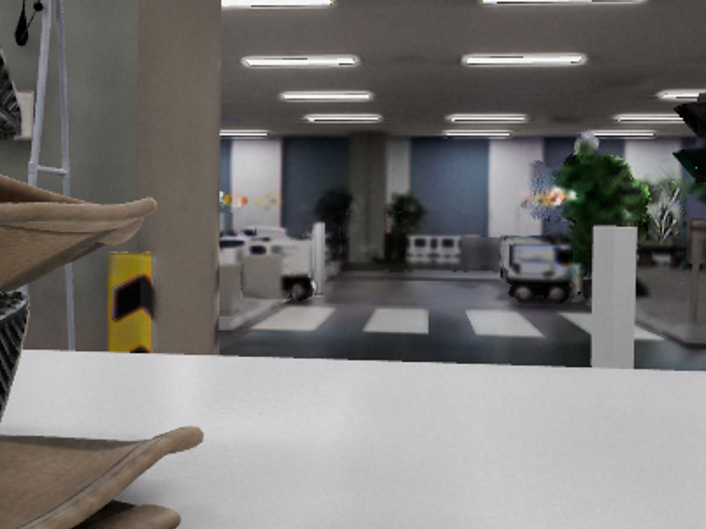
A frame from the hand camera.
Q: Which is closer to where the photo was taken from, the spot at pixel (241,389) or the spot at pixel (106,120)? Use a full sentence.
A: From the camera's viewpoint, the closer of the spot at pixel (241,389) and the spot at pixel (106,120) is the spot at pixel (241,389).
Q: Need to know if the spot at pixel (415,464) is further from the camera than the spot at pixel (504,413). (yes/no)
A: No
Q: Which is the more distant of the spot at pixel (122,239) and the spot at pixel (7,239)? Use a full sentence.
A: Comparing how far the spot at pixel (122,239) and the spot at pixel (7,239) are from the camera, the farther is the spot at pixel (122,239).
Q: How far from the camera would you say the spot at pixel (129,420) is, in centimeters? Use a full sentence.
A: The camera sees the spot at pixel (129,420) at a depth of 34.7 cm.
Q: distance from the spot at pixel (7,239) to the spot at pixel (129,420), in centimeters? Use a full sentence.
A: The segment joining the spot at pixel (7,239) and the spot at pixel (129,420) has a length of 14.0 cm.
